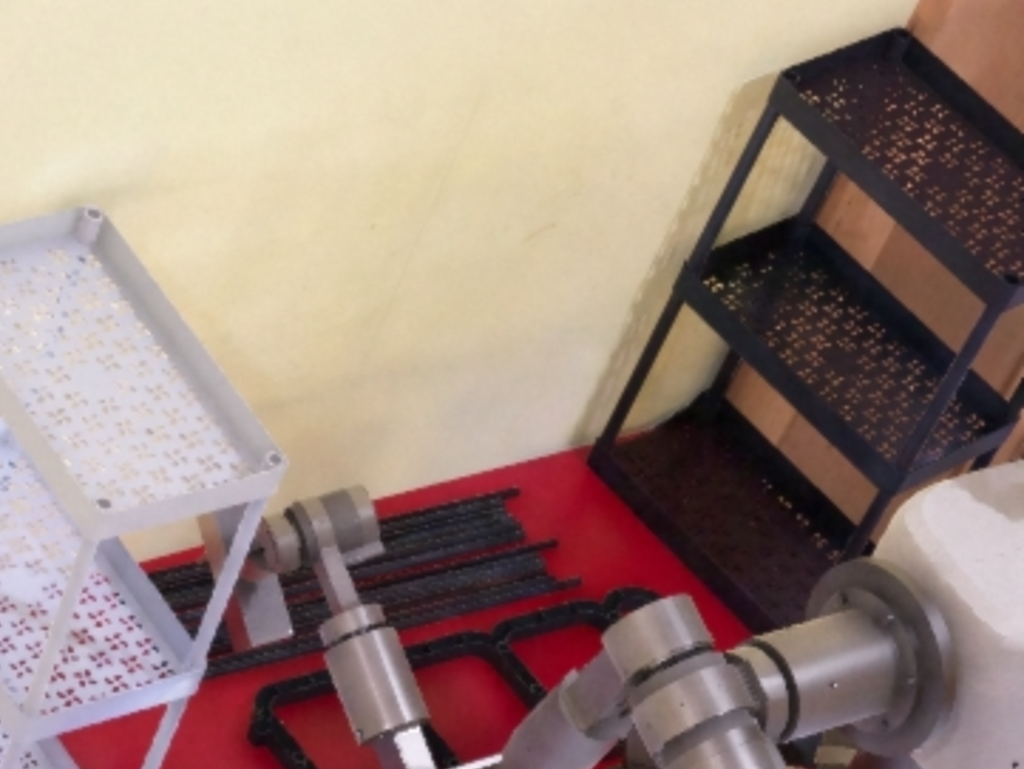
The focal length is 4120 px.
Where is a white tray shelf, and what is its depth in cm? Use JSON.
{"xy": [21, 432], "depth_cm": 364.5}
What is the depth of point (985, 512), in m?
3.602
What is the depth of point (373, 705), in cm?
381.2
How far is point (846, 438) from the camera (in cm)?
436.3
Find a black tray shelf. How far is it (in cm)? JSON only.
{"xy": [858, 66], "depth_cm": 437.9}
